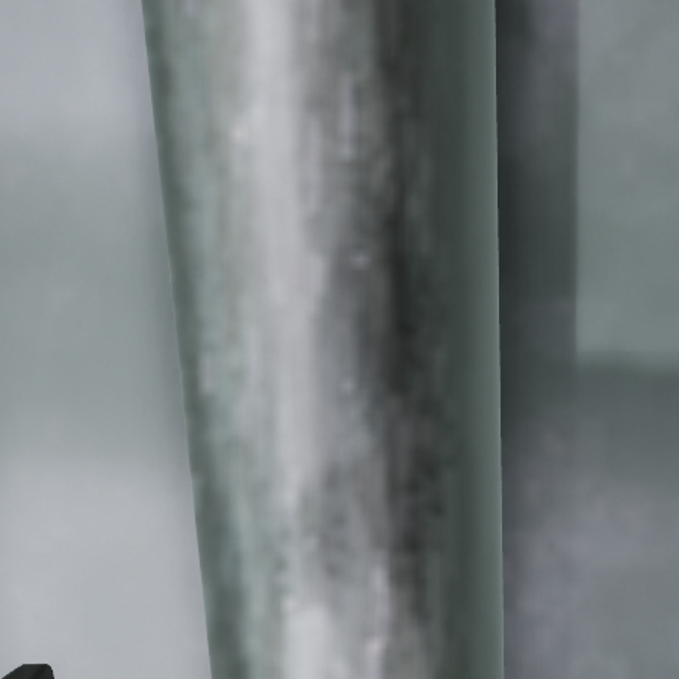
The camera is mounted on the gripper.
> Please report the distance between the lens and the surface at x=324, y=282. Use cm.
Looks like 12 cm.
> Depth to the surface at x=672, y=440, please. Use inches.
The camera is 6 in from the surface at x=672, y=440.
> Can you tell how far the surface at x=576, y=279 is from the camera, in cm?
Depth: 15 cm.
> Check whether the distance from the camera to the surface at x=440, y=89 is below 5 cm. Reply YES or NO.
NO
